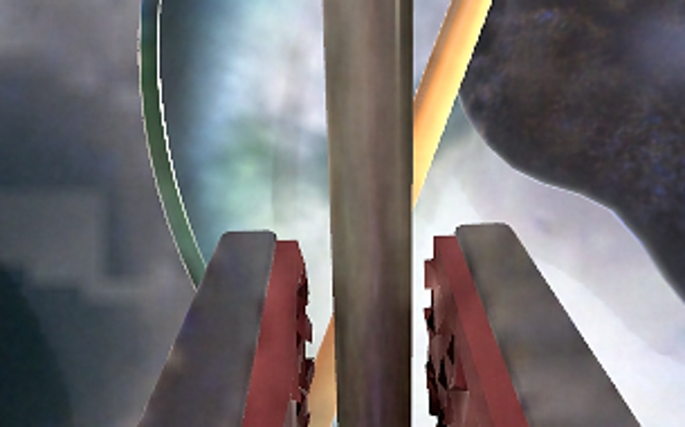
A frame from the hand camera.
Q1. Would you say point (537, 73) or point (72, 225) is farther from the camera? Tell me briefly.
A1. That's point (72, 225).

Q2. Would you say point (174, 113) or point (147, 223) is farther from the camera? Tell me briefly.
A2. That's point (147, 223).

Q3. Would you say point (656, 410) or point (131, 300) is farther from the camera? Tell me briefly.
A3. That's point (131, 300).

Q4. Point (290, 120) is how far from the camera? Tell me briefly.
A4. It's roughly 0.189 m from the lens.

Q5. Point (537, 73) is how far from point (147, 223)? Tell me briefly.
A5. ~0.128 m

Q6. What distance is there between point (290, 120) and point (131, 300)? Tell me briefly.
A6. It comes to 0.089 m.

